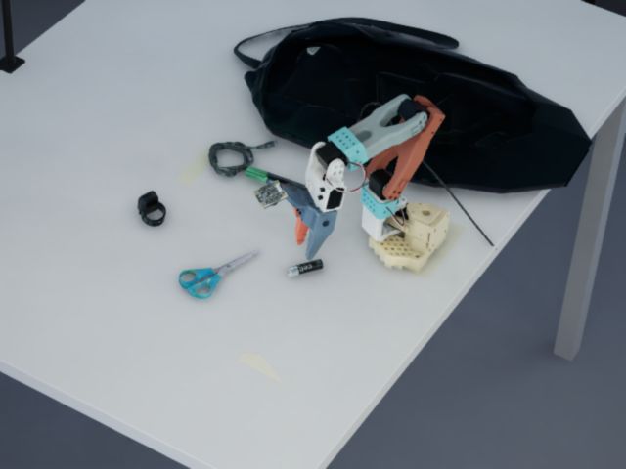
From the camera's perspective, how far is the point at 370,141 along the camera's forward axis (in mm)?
2432

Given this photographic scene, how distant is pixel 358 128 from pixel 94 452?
1.085 meters

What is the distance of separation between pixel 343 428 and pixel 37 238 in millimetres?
551

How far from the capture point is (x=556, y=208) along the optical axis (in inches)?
151.38

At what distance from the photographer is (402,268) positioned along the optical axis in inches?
101.42

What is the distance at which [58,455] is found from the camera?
3266 millimetres

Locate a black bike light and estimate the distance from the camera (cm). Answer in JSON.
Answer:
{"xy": [144, 206], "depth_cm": 261.2}

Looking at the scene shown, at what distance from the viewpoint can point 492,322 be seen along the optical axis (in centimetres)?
357.7

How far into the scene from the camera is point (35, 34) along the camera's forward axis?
421.4 cm

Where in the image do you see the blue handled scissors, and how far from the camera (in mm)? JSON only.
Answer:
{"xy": [197, 273], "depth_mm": 2534}

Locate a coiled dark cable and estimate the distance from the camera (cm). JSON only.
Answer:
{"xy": [235, 169], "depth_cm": 270.3}

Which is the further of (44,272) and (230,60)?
(230,60)

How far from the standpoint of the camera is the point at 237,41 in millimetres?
2962

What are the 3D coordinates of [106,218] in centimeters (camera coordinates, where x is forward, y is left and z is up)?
(262.3, 29.9, 2.3)

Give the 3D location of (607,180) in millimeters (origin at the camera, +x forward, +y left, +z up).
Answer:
(3203, -520, 96)

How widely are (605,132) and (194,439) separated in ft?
3.756

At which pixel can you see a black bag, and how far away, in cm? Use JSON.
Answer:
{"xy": [497, 151], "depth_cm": 269.7}

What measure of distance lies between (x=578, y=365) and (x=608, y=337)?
0.347 ft

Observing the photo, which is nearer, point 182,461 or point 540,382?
point 182,461

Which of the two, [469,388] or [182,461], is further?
[469,388]

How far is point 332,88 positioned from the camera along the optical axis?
9.425 feet
